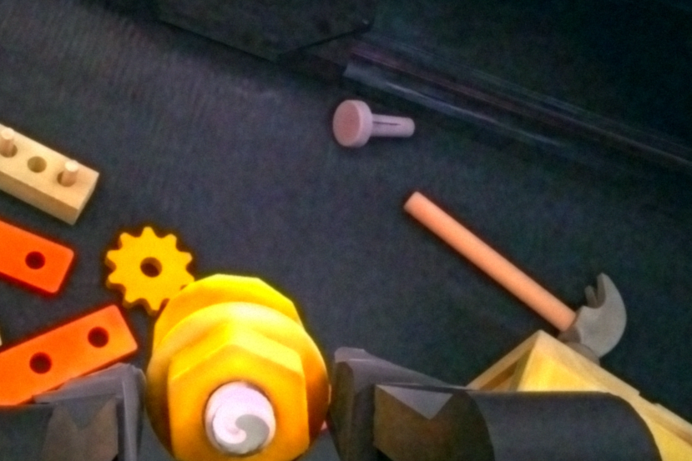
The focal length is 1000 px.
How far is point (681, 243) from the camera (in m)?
0.722
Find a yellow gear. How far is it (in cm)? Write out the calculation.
Location: (133, 282)
Edge pixels: (120, 290), (176, 241)
Size in the image = √((176 − 120)² + (290 − 241)²) = 74 px
True size ≈ 4.6 cm
Depth = focal length × true size ÷ size in the image = 1000 × 4.6 ÷ 74 = 62.2 cm
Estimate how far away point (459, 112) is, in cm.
74.4
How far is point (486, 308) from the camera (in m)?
0.650
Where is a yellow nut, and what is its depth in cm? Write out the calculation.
Location: (204, 365)
Edge pixels: (172, 326), (301, 455)
Size in the image = √((301 − 172)² + (455 − 326)²) = 182 px
True size ≈ 3.2 cm
Depth = focal length × true size ÷ size in the image = 1000 × 3.2 ÷ 182 = 17.6 cm
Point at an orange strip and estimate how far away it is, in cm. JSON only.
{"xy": [12, 364], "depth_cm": 54.6}
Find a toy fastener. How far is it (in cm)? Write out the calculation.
Location: (347, 126)
Edge pixels: (333, 123), (414, 123)
Size in the image = 414 − 333 = 81 px
True size ≈ 5.9 cm
Depth = focal length × true size ÷ size in the image = 1000 × 5.9 ÷ 81 = 72.8 cm
